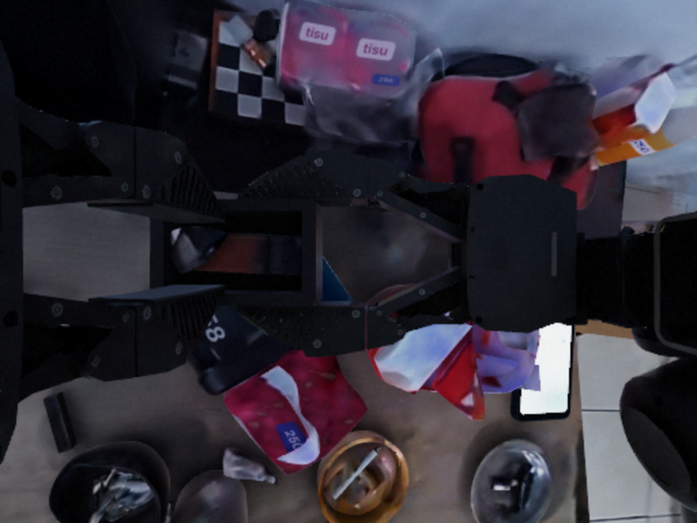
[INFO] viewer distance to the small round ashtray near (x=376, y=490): 41 centimeters.
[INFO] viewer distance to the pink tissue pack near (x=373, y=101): 59 centimeters.
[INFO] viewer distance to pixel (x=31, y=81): 44 centimeters.
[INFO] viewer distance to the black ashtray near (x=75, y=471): 32 centimeters.
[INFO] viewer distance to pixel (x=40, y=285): 33 centimeters.
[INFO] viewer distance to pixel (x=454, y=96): 62 centimeters.
